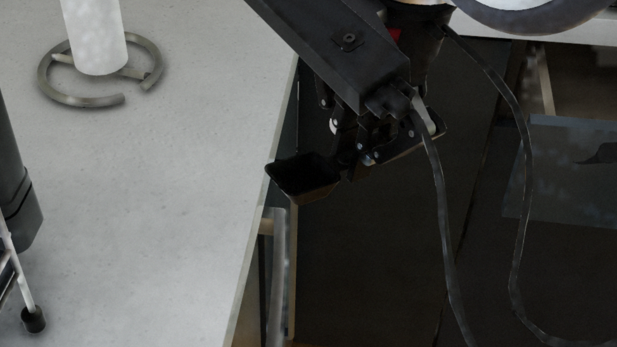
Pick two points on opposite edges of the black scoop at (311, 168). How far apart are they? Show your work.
Real size ≈ 4.1 cm
Endpoints: (306, 152), (320, 198)
Apparent size = √((320 − 306)² + (198 − 152)²) = 48 px
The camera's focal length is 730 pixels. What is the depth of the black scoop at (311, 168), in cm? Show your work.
Depth = focal length × real size / apparent size = 730 × 4.1 / 48 = 62.4 cm
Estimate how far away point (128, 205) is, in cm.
67.8
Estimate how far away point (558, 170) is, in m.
0.850
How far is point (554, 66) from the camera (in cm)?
107.9
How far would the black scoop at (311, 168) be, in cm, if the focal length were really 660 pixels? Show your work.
Depth = focal length × real size / apparent size = 660 × 4.1 / 48 = 56.4 cm
